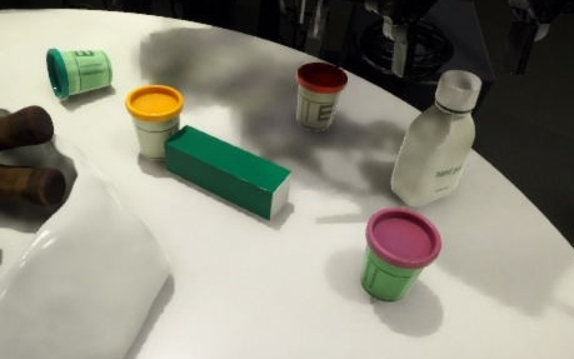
**Tell me the distance from the viewpoint to the pink lid play dough container at (374, 282).**
It's roughly 34.6 centimetres from the lens.

**Of the bottle at (432, 171) and the green lid play dough container at (78, 61), which is a longer way from the camera?**
I think the green lid play dough container.

**So is the green block at (253, 173) further from the camera than 17 centimetres, would you say?**
Yes.

**need distance the green lid play dough container at (78, 61) to the bottle at (432, 171)**
It comes to 36.2 centimetres.

